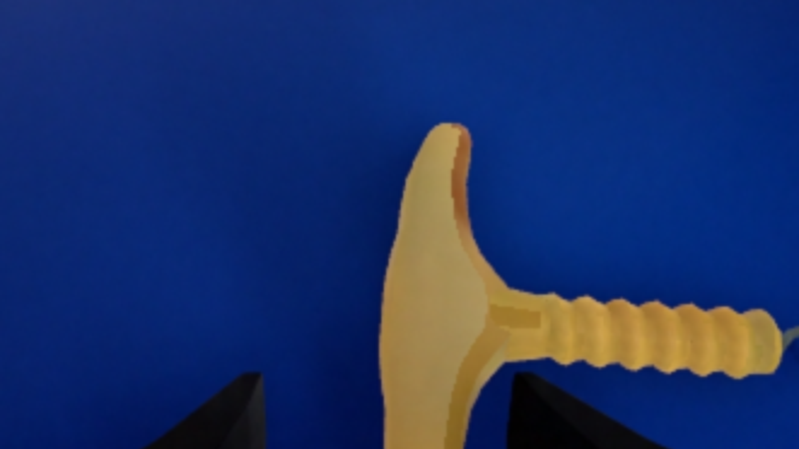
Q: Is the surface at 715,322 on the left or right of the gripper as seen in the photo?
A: Right.
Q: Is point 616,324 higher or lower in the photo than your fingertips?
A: Higher.
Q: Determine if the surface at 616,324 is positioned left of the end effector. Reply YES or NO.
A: NO.
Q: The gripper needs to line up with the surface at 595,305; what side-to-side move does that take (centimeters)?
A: Right by 3.4 centimeters.
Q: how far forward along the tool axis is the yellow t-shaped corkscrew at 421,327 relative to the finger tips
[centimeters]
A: 1.0 centimeters.
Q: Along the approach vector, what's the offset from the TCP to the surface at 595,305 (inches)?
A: 0.6 inches.
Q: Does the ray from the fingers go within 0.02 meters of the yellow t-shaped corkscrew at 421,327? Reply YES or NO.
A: YES.
